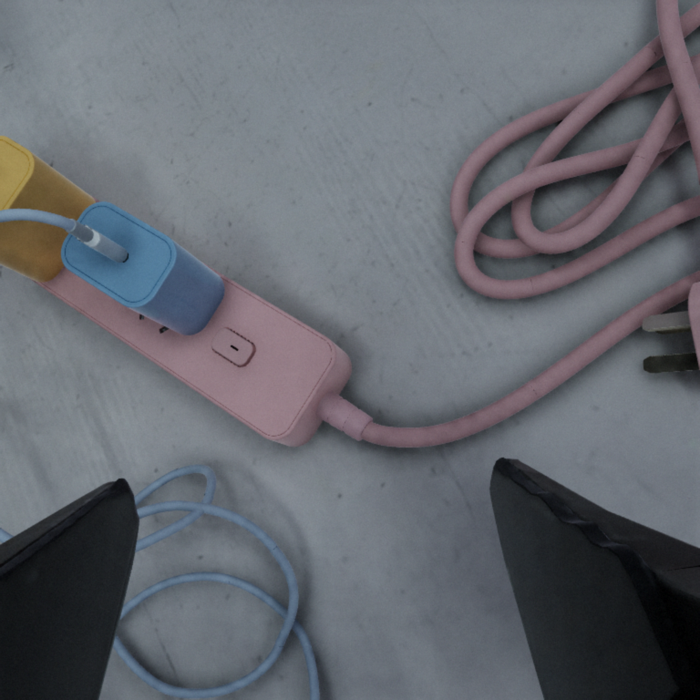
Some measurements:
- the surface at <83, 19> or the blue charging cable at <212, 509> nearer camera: The blue charging cable at <212, 509>
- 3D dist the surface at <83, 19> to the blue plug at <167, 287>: 20 cm
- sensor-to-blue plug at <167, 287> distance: 24 cm
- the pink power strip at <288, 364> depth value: 26 cm
